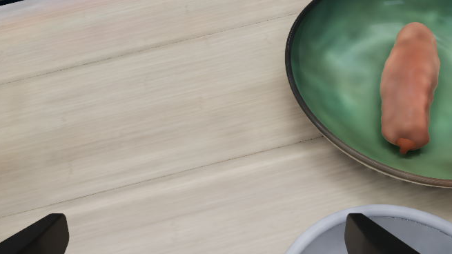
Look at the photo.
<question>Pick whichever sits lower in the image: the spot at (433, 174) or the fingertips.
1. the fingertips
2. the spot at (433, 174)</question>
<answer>1</answer>
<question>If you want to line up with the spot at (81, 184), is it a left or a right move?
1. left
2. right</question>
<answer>1</answer>
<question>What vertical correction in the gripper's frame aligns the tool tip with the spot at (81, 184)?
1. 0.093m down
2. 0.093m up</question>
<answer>1</answer>
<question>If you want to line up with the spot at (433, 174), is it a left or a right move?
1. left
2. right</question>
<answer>2</answer>
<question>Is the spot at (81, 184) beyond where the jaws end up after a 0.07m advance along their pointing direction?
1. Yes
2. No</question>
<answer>1</answer>
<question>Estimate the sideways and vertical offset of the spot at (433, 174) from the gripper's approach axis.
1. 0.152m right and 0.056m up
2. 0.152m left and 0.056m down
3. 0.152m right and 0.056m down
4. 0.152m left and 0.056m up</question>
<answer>3</answer>
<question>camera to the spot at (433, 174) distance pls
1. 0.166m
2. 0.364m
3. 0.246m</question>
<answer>3</answer>
